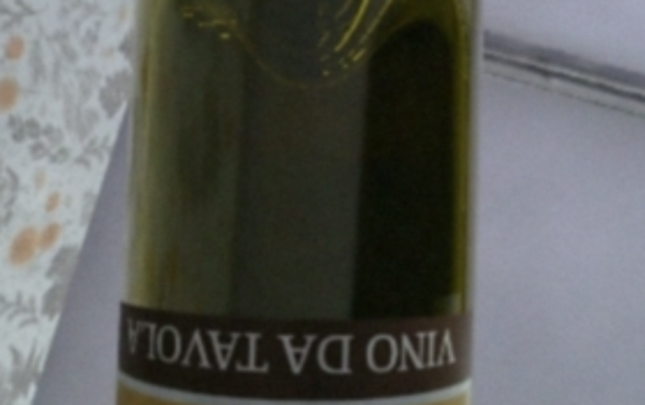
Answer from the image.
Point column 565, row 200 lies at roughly 73.5 centimeters from the camera.
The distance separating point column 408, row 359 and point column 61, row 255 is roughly 65.8 centimeters.
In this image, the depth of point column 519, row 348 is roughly 72.5 centimeters.
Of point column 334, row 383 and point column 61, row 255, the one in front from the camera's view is point column 334, row 383.
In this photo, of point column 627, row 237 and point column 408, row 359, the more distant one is point column 627, row 237.
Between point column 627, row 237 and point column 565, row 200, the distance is 8.2 centimeters.
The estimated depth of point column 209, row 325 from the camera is 10.2 centimeters.
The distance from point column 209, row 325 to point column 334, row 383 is 2.2 centimeters.
